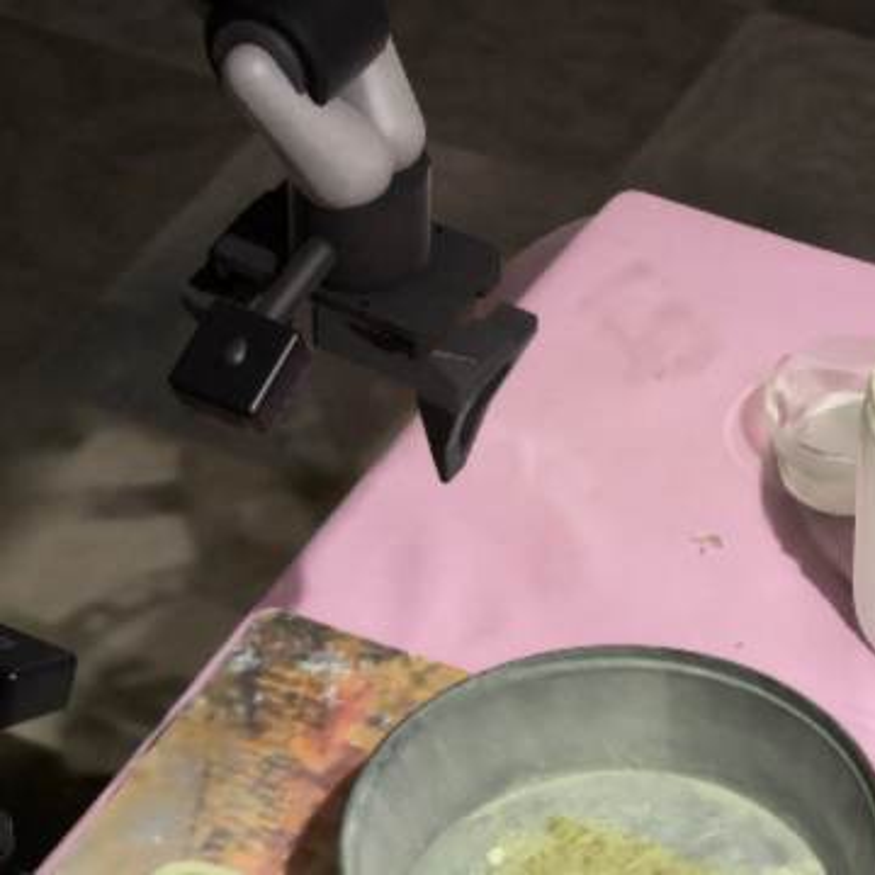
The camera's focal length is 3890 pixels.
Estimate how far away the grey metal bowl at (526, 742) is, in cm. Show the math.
Real size ≈ 21.3 cm
Edges: (367, 759), (869, 759)
Apparent size = 869 - 367 = 502 px
Depth = focal length · real size / apparent size = 3890 · 21.3 / 502 = 165.1 cm
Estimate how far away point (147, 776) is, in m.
1.720
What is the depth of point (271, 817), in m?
1.703
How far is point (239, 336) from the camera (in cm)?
152.3
